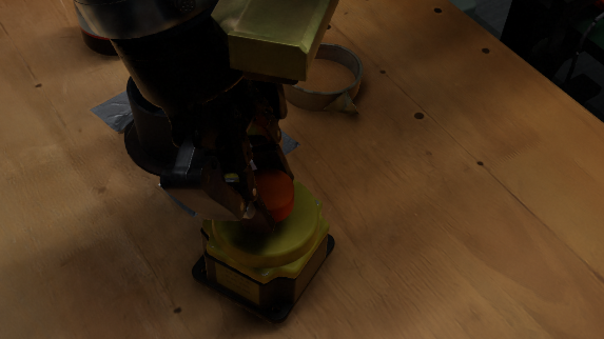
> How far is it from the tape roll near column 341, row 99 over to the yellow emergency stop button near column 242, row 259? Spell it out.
two hundred twenty-seven millimetres
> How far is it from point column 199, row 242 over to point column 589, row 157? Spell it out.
three hundred seventy millimetres
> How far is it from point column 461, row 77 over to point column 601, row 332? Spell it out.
two hundred ninety-five millimetres
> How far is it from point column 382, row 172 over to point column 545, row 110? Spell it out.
one hundred ninety-one millimetres
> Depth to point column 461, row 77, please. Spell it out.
seven hundred thirty millimetres
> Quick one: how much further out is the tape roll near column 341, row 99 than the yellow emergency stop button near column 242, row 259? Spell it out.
one hundred sixty-nine millimetres
